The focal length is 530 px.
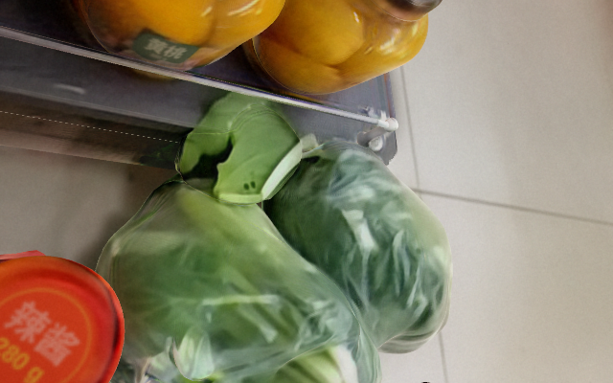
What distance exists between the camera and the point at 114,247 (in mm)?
355

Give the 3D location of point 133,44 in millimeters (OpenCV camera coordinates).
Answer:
(-106, -90, 322)

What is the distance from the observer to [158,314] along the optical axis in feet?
1.03

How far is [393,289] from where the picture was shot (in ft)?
1.41

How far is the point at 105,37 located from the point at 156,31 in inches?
1.91

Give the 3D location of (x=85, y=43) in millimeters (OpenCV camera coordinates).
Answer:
(-149, -100, 357)

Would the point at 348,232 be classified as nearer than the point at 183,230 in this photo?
No

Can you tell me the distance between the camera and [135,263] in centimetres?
33.3

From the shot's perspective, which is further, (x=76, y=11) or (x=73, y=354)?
(x=76, y=11)

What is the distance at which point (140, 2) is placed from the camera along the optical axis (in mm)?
286

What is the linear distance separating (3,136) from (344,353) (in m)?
0.29

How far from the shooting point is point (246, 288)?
0.34 m

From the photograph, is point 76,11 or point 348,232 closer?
point 76,11

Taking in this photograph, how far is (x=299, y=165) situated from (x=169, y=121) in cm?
11.7

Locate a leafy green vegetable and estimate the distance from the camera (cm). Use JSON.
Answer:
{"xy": [236, 167], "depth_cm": 39.8}

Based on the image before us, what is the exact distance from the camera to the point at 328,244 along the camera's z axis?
41.5 centimetres

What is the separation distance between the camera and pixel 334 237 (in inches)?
16.36

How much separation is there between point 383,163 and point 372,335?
0.504 feet
